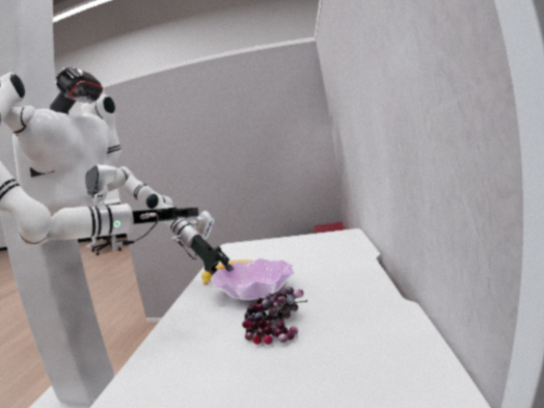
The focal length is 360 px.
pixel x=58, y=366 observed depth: 96.5 cm.
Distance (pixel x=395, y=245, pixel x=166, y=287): 194.3 cm.
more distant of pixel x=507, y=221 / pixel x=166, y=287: Pixel x=166, y=287.
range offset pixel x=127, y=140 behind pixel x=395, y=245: 140.6 cm.
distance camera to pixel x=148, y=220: 68.2 cm.
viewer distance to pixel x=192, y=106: 227.5 cm.
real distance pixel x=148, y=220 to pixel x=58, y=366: 73.6 cm.
